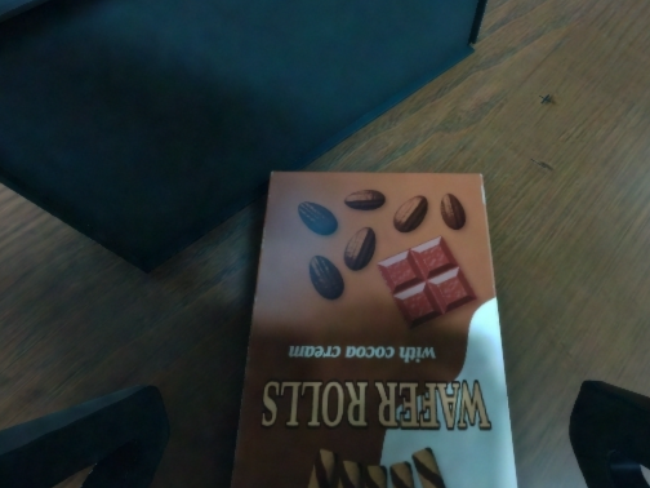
[request] Give me the depth of the surface at [413, 147].
[reply] approximately 15.9 cm
[request] distance camera the surface at [630, 350]
[reply] approximately 10.8 cm
[request] distance the surface at [423, 355] and the surface at [448, 75]
[reply] approximately 14.2 cm
[request] Which sits in front relative to the camera, the surface at [335, 444] or the surface at [614, 115]?
[reply] the surface at [335, 444]
